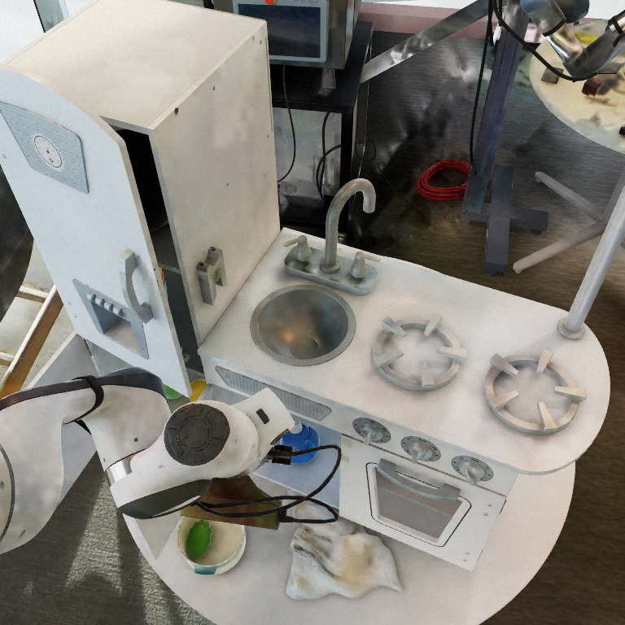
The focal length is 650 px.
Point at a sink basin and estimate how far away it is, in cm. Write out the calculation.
Location: (291, 325)
Edges: (250, 325), (356, 325)
Span in pixels = 356 - 250 = 106 px
True span ≈ 16.6 cm
Depth = focal length · true span / span in pixels = 650 · 16.6 / 106 = 101.8 cm
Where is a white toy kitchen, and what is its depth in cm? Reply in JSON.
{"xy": [201, 80], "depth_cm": 77.8}
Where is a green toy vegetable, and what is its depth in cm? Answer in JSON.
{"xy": [198, 539], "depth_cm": 122.7}
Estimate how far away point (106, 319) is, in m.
1.047
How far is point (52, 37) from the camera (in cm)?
85.3
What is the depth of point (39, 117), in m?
0.723
